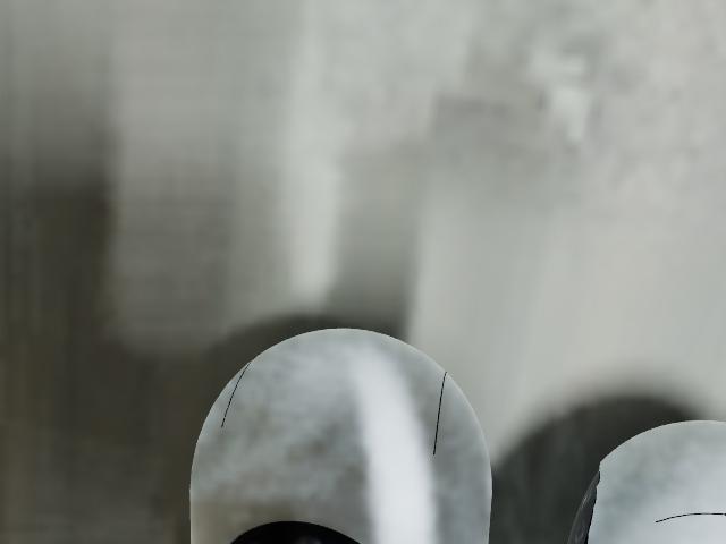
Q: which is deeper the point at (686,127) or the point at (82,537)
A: the point at (82,537)
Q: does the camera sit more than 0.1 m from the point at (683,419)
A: yep
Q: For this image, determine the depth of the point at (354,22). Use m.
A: 0.16 m
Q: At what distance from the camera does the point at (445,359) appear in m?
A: 0.19 m
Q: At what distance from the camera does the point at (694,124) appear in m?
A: 0.17 m
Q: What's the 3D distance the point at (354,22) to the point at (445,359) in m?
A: 0.09 m
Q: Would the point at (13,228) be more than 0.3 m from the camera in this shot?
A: nope
